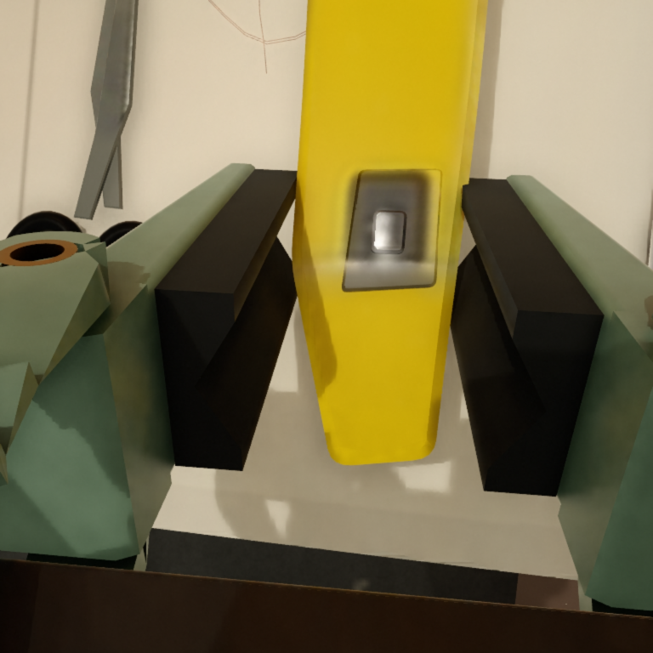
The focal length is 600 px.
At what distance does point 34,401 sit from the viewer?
0.159 feet

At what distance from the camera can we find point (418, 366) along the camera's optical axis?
0.093 meters

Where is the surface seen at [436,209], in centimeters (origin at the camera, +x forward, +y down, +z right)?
(9.2, -1.8, 1.7)

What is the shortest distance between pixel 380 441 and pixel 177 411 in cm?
4.1

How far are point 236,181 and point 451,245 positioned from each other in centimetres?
3.4

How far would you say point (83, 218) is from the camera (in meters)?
0.145

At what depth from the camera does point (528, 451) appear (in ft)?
0.200

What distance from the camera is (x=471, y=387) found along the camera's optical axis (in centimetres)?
7.5

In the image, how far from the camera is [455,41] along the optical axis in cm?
9.4

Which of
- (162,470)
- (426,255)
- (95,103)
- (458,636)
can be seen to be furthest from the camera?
(95,103)

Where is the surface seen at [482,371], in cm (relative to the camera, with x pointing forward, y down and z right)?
(7.5, 0.6, 1.9)

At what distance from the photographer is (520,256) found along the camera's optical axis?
66 mm

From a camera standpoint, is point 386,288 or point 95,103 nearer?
point 386,288

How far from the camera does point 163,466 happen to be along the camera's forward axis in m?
0.062

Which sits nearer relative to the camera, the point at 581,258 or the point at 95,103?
the point at 581,258

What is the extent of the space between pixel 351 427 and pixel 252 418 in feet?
0.094

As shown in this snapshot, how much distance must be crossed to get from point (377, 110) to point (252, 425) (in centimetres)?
5.4
